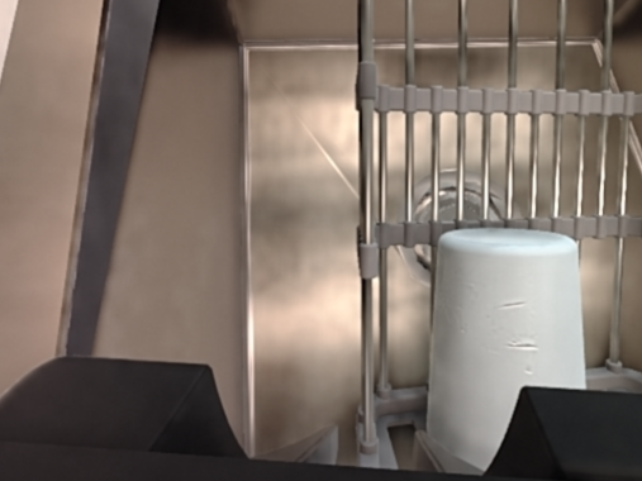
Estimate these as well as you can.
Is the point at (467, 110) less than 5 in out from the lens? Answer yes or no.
No
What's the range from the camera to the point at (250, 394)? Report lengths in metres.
The distance from the camera to the point at (250, 394) is 0.298 m.
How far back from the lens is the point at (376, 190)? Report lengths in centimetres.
The distance from the camera to the point at (376, 190) is 33.0 cm.
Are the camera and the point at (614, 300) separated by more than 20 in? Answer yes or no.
No
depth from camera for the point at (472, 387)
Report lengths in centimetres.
The distance between the lens and the point at (472, 387) is 20.1 cm.
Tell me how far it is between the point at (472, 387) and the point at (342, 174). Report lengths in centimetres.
From the point at (472, 387) to the point at (342, 174) it is 19.2 cm.
